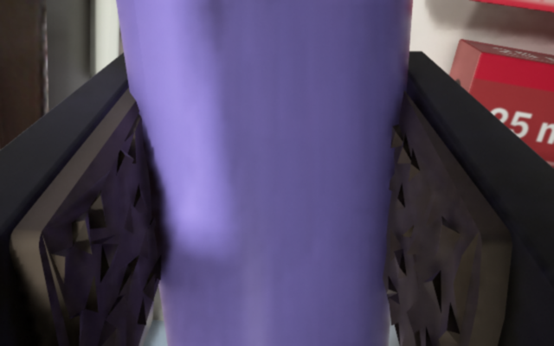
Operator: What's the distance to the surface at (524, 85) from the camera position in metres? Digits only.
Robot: 0.288
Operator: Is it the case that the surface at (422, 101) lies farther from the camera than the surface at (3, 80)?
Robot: Nope.
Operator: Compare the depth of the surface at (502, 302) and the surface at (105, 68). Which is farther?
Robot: surface at (105, 68)
